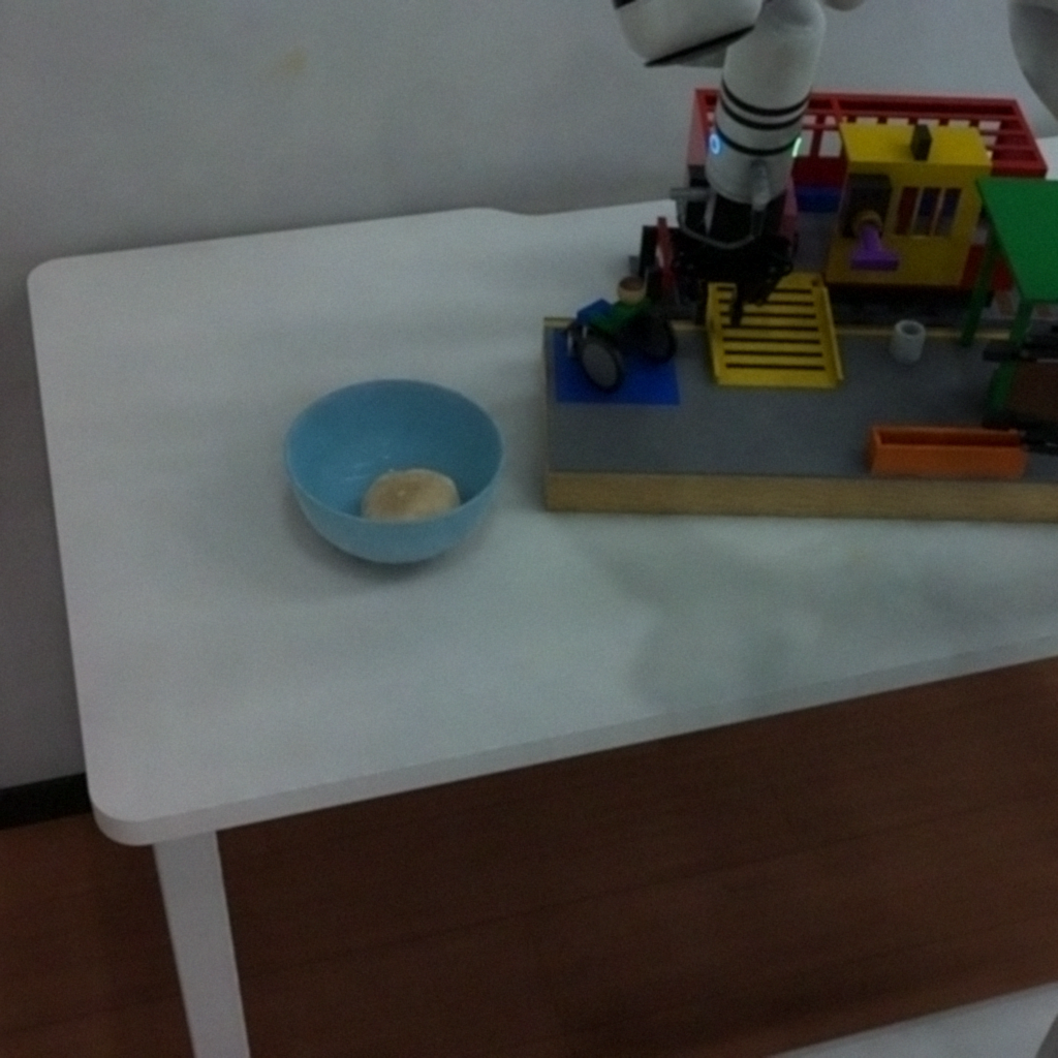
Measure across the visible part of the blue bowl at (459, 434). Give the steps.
True size ~ 14.7 cm
Edge pixels: (287, 471), (501, 471)
Size in pixels = 501 - 287 = 214 px
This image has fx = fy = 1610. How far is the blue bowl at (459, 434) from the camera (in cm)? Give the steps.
Distance = focal length * true size / size in pixels = 1610 * 14.7 / 214 = 110.6 cm
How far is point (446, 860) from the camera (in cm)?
182.4
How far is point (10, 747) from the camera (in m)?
1.750
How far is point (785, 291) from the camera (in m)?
1.271
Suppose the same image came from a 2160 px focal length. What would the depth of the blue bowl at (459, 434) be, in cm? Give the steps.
Distance = focal length * true size / size in pixels = 2160 * 14.7 / 214 = 148.4 cm
